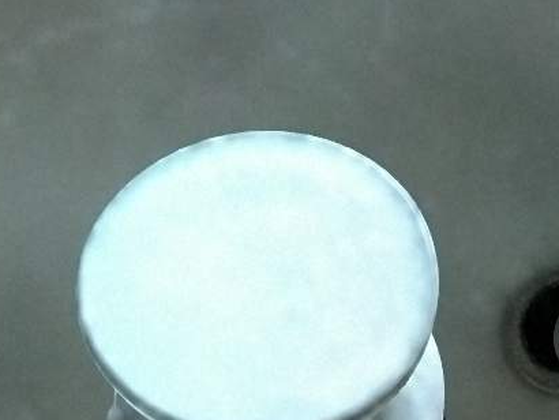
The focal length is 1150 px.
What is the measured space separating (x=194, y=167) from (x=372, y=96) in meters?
0.364

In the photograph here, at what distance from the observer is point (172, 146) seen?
452 millimetres

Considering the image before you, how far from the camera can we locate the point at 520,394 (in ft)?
1.600

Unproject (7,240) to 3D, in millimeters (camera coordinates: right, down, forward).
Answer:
(-99, 11, 430)

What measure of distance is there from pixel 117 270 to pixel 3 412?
0.342 m

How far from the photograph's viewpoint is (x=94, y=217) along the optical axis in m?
0.445

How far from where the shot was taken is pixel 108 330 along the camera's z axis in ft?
0.328

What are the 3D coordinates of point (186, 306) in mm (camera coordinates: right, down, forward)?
(-8, 8, 100)

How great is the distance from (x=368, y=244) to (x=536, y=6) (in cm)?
38.5

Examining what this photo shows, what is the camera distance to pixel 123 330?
100 millimetres

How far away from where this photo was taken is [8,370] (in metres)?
0.431

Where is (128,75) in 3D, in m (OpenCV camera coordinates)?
(-0.057, -0.051, 0.441)

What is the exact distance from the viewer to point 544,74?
1.548ft

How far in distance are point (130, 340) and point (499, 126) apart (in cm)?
39.3

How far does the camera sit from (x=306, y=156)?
4.23 inches

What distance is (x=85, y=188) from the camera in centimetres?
44.2
